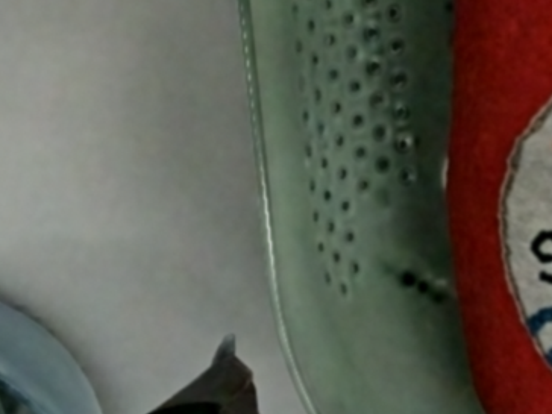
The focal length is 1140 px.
Input: how far past the surface at (528, 247) is the surface at (225, 59), depth-wise
No need to be exact. Write numbers in words.
Output: two inches
Input: need distance the surface at (116, 32) to the surface at (537, 235)
No need to be exact. Write numbers in words.
Output: five inches
Input: Find the distance between the surface at (84, 173) and the camera. No need to be exact. Write numbers in words.
Output: thirteen inches
Input: Quick one: depth of the surface at (537, 235)? No need to be exact. Write numbers in words.
Output: ten inches
Input: Distance between the surface at (84, 173) and the surface at (376, 294) please
No need to be exact. Write numbers in words.
Output: four inches
Input: Seen from the camera, which is farther off, the surface at (486, 88) or the surface at (376, 294)?
Output: the surface at (376, 294)
